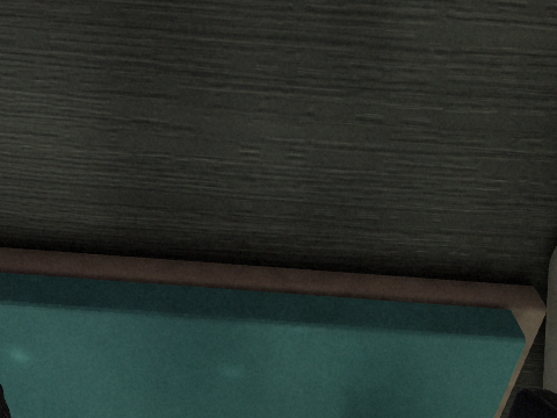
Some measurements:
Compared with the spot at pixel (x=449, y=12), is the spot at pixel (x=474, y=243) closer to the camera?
no
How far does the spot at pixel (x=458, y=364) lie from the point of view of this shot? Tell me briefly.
241mm or so.
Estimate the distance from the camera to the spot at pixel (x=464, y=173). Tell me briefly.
237mm or so.
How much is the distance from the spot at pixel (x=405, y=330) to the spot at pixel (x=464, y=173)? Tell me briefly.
Approximately 66mm.
